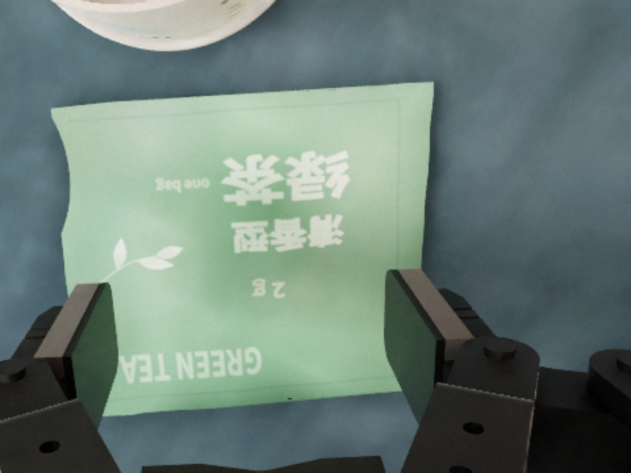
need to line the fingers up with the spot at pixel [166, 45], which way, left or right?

With the gripper as reference, the spot at pixel [166, 45] sits to the left.

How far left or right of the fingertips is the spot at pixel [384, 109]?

Relative to the jaws, the side-to-side position of the spot at pixel [384, 109] is 35 millimeters to the right.

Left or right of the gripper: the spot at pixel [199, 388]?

With the gripper as reference, the spot at pixel [199, 388] sits to the left.

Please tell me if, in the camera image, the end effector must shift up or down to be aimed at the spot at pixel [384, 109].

In the gripper's camera frame, the direction toward the spot at pixel [384, 109] is up.

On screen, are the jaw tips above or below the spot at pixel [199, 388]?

The jaw tips appear above the spot at pixel [199, 388] in the photo.

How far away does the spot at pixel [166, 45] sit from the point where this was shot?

Looking through the camera, the spot at pixel [166, 45] is about 168 millimeters away.

